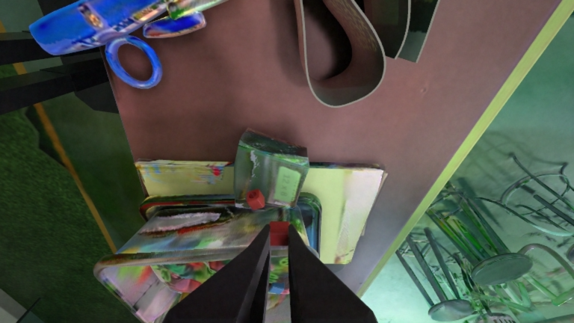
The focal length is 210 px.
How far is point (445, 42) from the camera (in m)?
0.14
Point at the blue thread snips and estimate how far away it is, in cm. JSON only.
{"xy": [114, 21], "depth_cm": 12.1}
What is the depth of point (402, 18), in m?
0.09
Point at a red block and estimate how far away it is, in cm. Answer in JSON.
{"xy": [253, 195], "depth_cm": 16.8}
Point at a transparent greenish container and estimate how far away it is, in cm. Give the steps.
Location: (278, 170)
Edges: (234, 164), (301, 187)
Apparent size = √((301 − 234)² + (187 − 164)²) = 71 px
Physical size ≈ 5.7 cm
Distance = focal length × physical size ÷ apparent size = 210 × 5.7 ÷ 71 = 16.9 cm
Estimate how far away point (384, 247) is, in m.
0.26
